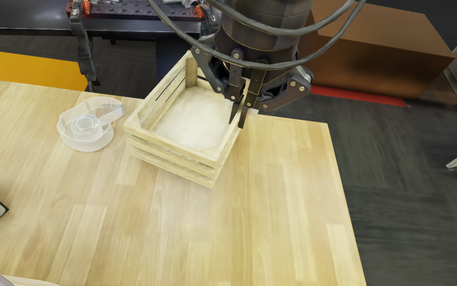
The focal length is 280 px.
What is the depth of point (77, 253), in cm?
32.7
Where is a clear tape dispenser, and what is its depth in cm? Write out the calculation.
Location: (97, 122)
Edge pixels: (63, 141), (124, 106)
Apparent size = sqrt((124 - 63)^2 + (141 - 106)^2) = 70 px
Actual size ≈ 9.8 cm
Depth = focal length * actual size / apparent size = 280 * 9.8 / 70 = 39.2 cm
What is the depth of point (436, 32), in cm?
168.3
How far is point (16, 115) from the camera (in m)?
0.42
